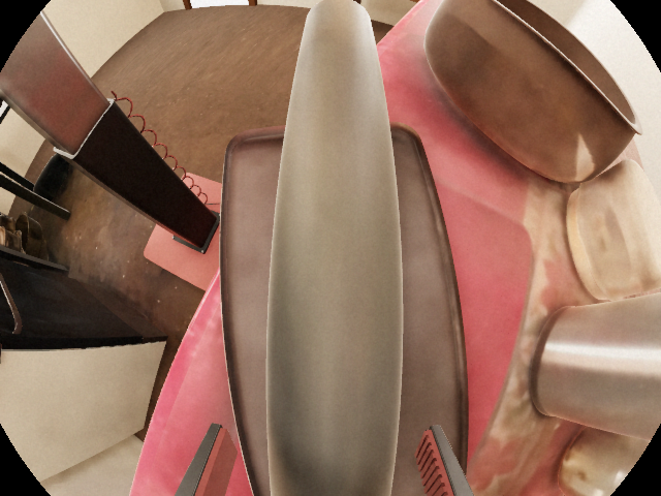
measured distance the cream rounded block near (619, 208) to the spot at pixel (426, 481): 328 millimeters
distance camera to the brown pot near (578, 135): 163 millimeters
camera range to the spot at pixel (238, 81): 1348 millimeters
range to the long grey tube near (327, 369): 105 millimeters
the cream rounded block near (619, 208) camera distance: 154 millimeters
